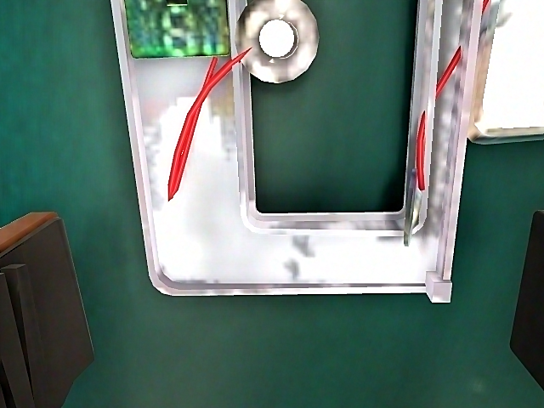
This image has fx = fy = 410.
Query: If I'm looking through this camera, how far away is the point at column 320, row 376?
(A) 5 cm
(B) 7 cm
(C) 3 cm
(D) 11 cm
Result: (D) 11 cm
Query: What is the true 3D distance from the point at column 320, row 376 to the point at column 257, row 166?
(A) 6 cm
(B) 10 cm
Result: (A) 6 cm
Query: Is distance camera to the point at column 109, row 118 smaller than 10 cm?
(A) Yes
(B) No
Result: (A) Yes
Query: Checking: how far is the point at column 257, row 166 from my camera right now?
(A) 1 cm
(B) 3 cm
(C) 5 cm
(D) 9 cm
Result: (D) 9 cm
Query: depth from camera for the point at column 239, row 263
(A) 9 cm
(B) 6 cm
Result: (A) 9 cm
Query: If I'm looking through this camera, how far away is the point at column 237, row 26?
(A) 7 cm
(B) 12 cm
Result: (A) 7 cm
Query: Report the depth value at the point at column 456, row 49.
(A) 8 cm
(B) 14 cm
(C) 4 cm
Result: (A) 8 cm
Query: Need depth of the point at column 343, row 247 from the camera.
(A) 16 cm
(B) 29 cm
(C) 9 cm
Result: (C) 9 cm
